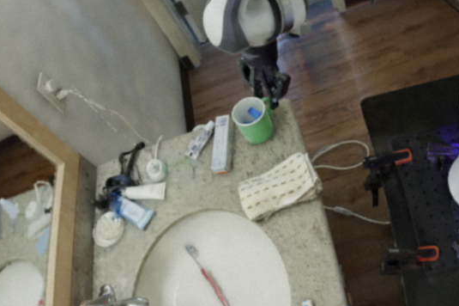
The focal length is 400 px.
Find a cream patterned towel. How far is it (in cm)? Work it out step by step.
Pixel: (285, 188)
Endpoints: (242, 204), (315, 170)
Apparent size = sqrt((315 - 242)**2 + (204 - 170)**2) = 81 px
True size ~ 16.1 cm
Distance = focal length * true size / apparent size = 400 * 16.1 / 81 = 79.5 cm
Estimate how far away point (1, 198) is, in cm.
74.9
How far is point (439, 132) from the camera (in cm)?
72.8
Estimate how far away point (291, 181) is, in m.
0.768
